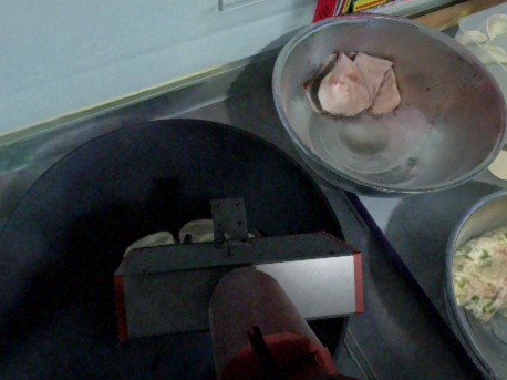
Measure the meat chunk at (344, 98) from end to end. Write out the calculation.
Real span ≈ 7.8 cm
Edge pixels: (330, 71), (353, 116)
Span in pixels = √((353 - 330)² + (116 - 71)²) = 51 px
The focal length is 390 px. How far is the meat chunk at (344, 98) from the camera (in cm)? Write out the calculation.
Distance from the camera = focal length × real span / span in pixels = 390 × 7.8 / 51 = 59.6 cm
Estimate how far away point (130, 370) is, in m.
0.402
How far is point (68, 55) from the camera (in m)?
0.505
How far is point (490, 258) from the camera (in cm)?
48.4
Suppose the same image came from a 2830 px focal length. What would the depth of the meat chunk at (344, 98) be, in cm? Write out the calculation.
Distance from the camera = focal length × real span / span in pixels = 2830 × 7.8 / 51 = 432.8 cm
